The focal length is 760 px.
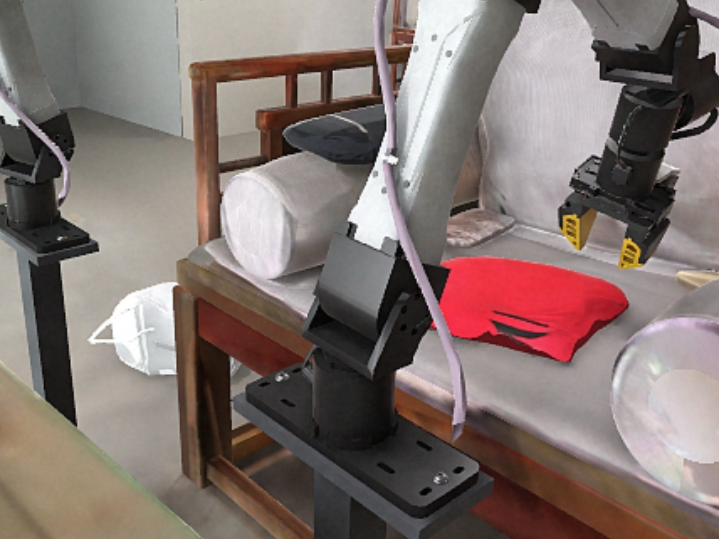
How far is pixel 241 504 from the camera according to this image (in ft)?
3.956

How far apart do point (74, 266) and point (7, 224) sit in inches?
47.29

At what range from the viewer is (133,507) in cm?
47.6

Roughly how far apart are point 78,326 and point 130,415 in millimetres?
426

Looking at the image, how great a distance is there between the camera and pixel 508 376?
0.790m

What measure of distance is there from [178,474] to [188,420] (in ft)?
0.434

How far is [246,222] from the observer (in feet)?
3.259

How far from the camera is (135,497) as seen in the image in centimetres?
48.5

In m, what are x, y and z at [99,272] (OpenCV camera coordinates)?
(-0.724, 0.008, 2.094)

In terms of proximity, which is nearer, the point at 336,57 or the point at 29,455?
the point at 29,455

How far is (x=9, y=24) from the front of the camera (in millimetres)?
875

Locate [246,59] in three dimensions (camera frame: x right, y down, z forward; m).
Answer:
(-0.166, -0.307, 1.088)

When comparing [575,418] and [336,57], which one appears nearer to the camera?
[575,418]

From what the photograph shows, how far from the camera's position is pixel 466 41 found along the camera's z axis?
513 millimetres

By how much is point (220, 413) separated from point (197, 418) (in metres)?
0.043

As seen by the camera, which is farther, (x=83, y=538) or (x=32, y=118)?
(x=32, y=118)

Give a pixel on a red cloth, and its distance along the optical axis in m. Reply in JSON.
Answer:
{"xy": [550, 299], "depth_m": 0.904}

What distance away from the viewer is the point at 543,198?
1.145 m
